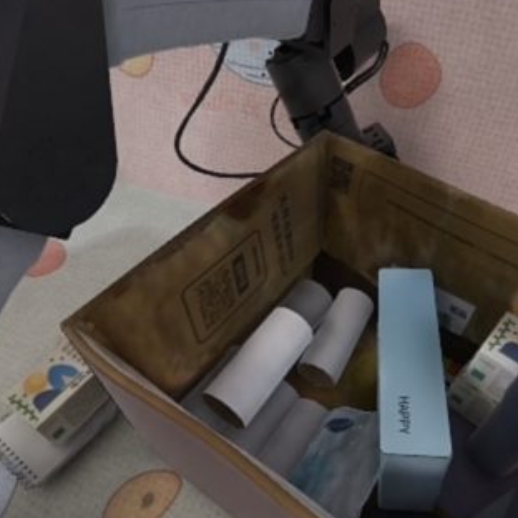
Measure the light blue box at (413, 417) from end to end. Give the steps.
Actual size: about 18.0 cm
Endpoints: (411, 269), (415, 511)
Apparent size = sqrt((415 - 411)^2 + (511 - 269)^2) = 242 px
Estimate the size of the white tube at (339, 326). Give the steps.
Actual size: about 10.1 cm
Endpoints: (312, 383), (358, 290)
Apparent size = sqrt((358 - 312)^2 + (383 - 290)^2) = 104 px
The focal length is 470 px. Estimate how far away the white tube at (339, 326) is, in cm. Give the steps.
Depth = focal length * actual size / apparent size = 470 * 10.1 / 104 = 45.6 cm
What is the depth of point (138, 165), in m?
0.661
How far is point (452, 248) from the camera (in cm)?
36.6
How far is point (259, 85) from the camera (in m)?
0.582
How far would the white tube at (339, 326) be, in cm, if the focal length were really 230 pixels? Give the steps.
Depth = focal length * actual size / apparent size = 230 * 10.1 / 104 = 22.3 cm
